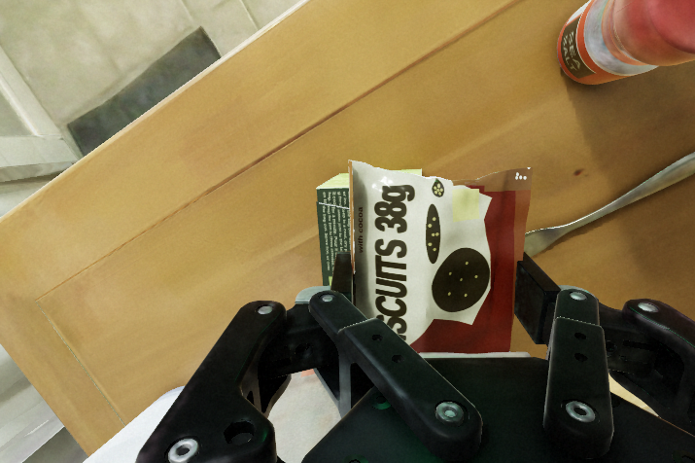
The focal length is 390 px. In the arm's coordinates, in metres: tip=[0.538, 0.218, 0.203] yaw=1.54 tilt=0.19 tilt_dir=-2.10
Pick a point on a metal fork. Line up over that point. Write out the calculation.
Metal fork: pixel (683, 166)
Where the gripper would land: (429, 202)
Gap right in the picture ≈ 0.182 m
Gap up in the picture ≈ 0.034 m
Picture right, in the arm's axes = (cos(yaw), sin(yaw)) = (cos(1.54), sin(1.54)) = (0.031, 1.000)
Picture up, in the arm's axes = (-sin(yaw), cos(yaw)) = (-1.000, 0.031)
Move = gap right × picture right + gap up × picture up = 0.182 × (0.031, 1.000) + 0.034 × (-1.000, 0.031) = (-0.028, 0.183) m
New position = tip + move = (0.538, 0.218) + (-0.028, 0.183) = (0.510, 0.401) m
Distance to move = √((-0.028)² + 0.183²) = 0.185 m
Lined up before the move (within 0.02 m)? 0.185 ≥ 0.02, so no
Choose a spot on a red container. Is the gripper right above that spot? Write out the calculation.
Red container: pixel (599, 46)
Where the gripper would land: (429, 202)
Gap right in the picture ≈ 0.090 m
Gap up in the picture ≈ 0.105 m
Picture right, in the arm's axes = (cos(yaw), sin(yaw)) = (cos(1.54), sin(1.54)) = (0.031, 1.000)
Picture up, in the arm's axes = (-sin(yaw), cos(yaw)) = (-1.000, 0.031)
Move = gap right × picture right + gap up × picture up = 0.090 × (0.031, 1.000) + 0.105 × (-1.000, 0.031) = (-0.102, 0.093) m
New position = tip + move = (0.538, 0.218) + (-0.102, 0.093) = (0.436, 0.311) m
Distance to move = √((-0.102)² + 0.093²) = 0.138 m
Lined up (within 0.02 m)? 0.138 ≥ 0.02, so no
